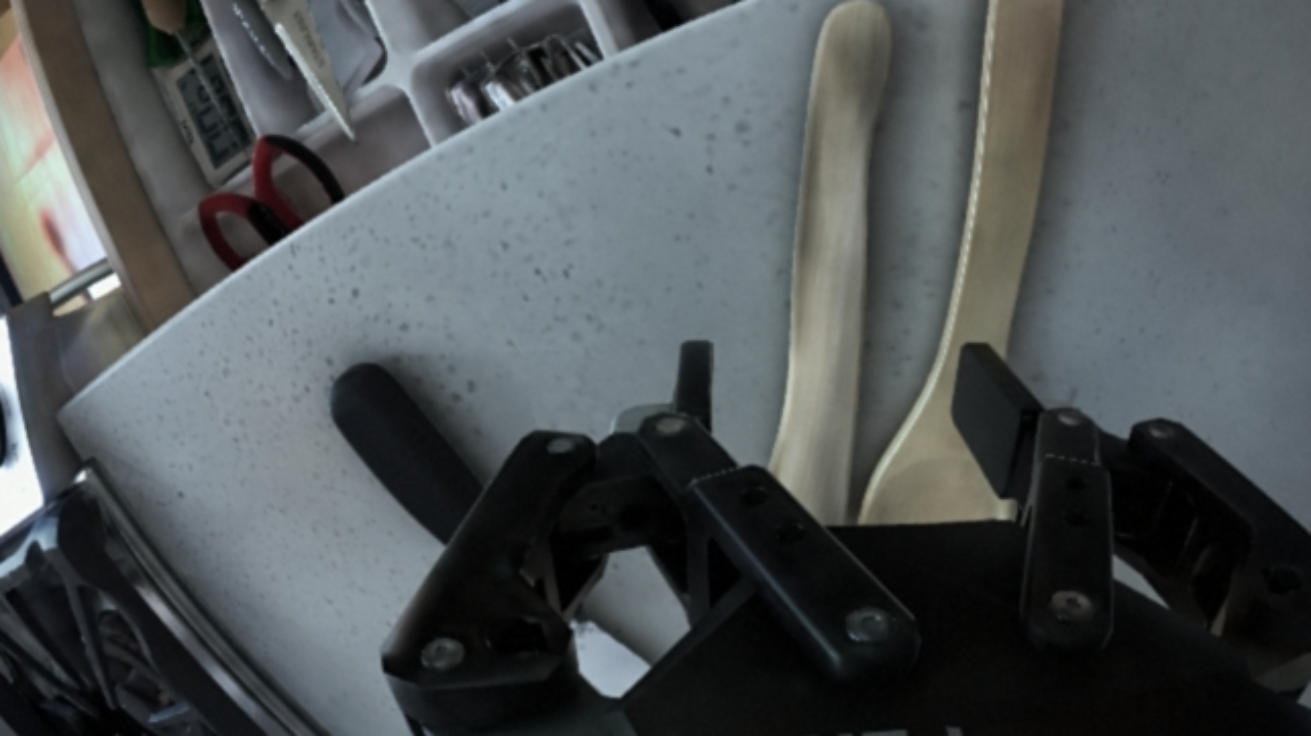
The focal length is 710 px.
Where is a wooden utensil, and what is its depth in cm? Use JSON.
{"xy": [853, 102], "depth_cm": 18.8}
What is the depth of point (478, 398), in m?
0.238
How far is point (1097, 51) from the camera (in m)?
0.184
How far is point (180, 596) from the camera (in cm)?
28.4
